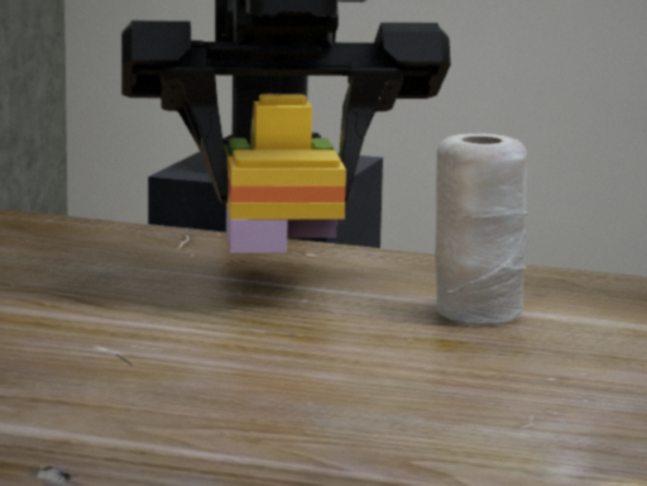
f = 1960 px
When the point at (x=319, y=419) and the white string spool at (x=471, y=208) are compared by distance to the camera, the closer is the point at (x=319, y=419).
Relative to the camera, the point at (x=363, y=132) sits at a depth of 111.6 centimetres.
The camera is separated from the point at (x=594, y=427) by 92.5 centimetres.
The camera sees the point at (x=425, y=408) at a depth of 94.6 centimetres.
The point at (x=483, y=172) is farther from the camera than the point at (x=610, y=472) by 19.9 centimetres.
